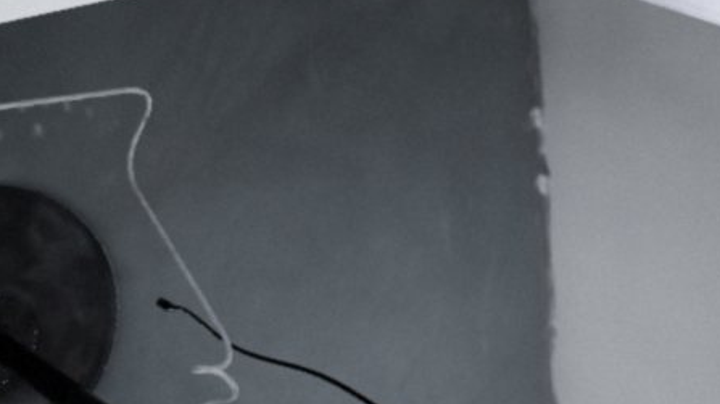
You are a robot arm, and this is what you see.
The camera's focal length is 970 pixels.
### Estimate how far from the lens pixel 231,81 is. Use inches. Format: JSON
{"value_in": 57.9}

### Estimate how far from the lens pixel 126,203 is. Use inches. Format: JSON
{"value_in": 54.5}

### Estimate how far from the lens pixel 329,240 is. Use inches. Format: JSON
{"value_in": 65.6}

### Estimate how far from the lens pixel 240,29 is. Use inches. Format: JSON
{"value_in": 57.7}

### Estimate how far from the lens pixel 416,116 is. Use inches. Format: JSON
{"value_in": 69.2}

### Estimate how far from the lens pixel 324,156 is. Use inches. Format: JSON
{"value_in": 64.0}

